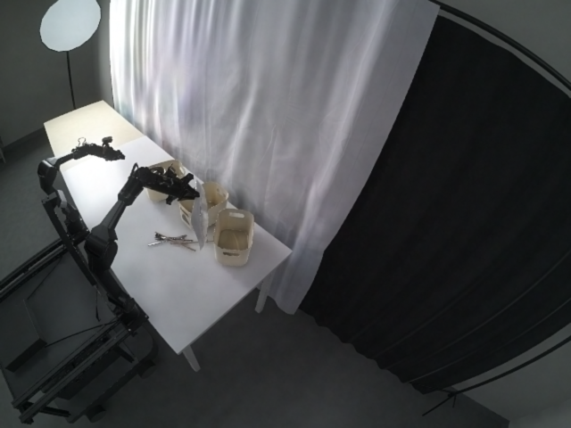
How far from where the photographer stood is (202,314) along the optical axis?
972mm

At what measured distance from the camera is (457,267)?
0.946 metres

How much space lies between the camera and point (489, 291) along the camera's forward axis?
0.867m

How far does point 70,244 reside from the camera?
739 mm

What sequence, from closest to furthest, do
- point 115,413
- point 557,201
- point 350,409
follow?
1. point 557,201
2. point 115,413
3. point 350,409

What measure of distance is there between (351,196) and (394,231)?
25.9 centimetres

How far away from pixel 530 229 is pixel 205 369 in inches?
73.87

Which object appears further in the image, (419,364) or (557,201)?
(419,364)

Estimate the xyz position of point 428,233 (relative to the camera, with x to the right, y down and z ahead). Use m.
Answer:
(0.611, 0.082, 0.983)

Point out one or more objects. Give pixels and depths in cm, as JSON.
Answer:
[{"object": "white plate", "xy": [202, 232], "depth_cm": 92.4}]

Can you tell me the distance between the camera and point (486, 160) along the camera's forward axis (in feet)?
2.280

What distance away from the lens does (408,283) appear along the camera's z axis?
1124 millimetres

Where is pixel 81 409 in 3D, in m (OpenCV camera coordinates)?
(-1.116, 1.072, 0.795)

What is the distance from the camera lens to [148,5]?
3.875ft

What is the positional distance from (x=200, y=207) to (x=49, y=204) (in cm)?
55.7

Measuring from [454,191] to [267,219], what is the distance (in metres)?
0.970

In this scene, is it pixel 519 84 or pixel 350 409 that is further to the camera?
pixel 350 409

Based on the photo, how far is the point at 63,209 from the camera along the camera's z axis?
90.5 cm
